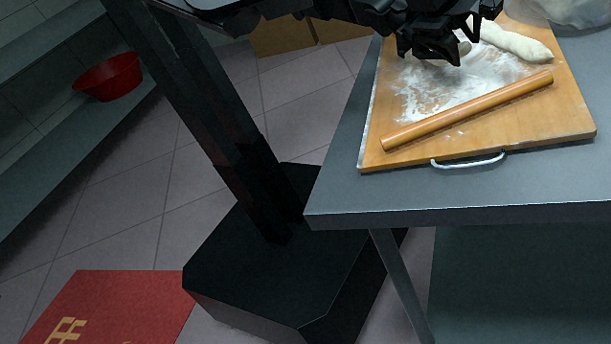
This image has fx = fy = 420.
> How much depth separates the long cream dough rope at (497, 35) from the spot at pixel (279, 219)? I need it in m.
0.610 metres
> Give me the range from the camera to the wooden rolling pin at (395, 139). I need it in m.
0.643 metres
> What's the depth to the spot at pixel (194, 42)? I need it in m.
1.065 metres
